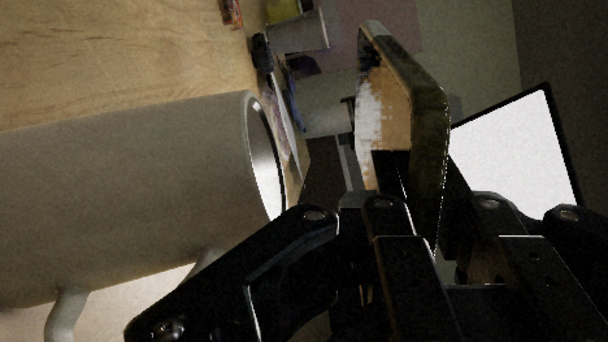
- Along the gripper's pointing direction, how far is the fingertip plane from the white mug at (63, 213)?
- 1.2 cm
- Tell me whether the white mug at (63, 213) is above or below the gripper axis in the wrist view, and how far.
- down by 2.1 cm
- is the white mug at (63, 213) more right than the gripper fingers
Reply YES or NO.
- NO
